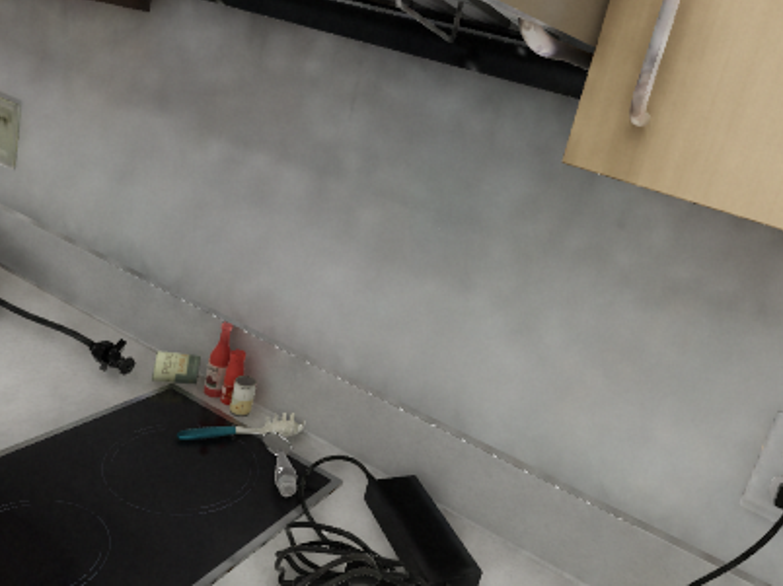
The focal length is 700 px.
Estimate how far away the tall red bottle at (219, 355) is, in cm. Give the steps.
Real size ≈ 11.1 cm
Opposite edges: (210, 397), (227, 323)
Apparent size = √((227 - 210)² + (397 - 323)²) = 76 px
Depth = focal length × real size / apparent size = 700 × 11.1 / 76 = 102.2 cm
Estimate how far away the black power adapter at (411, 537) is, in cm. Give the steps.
Real size ≈ 7.3 cm
Opposite edges: (393, 550), (443, 515)
Apparent size = √((443 - 393)² + (550 - 515)²) = 61 px
Depth = focal length × real size / apparent size = 700 × 7.3 / 61 = 83.8 cm
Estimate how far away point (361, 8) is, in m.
0.757
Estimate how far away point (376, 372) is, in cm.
91.5
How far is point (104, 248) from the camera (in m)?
1.120
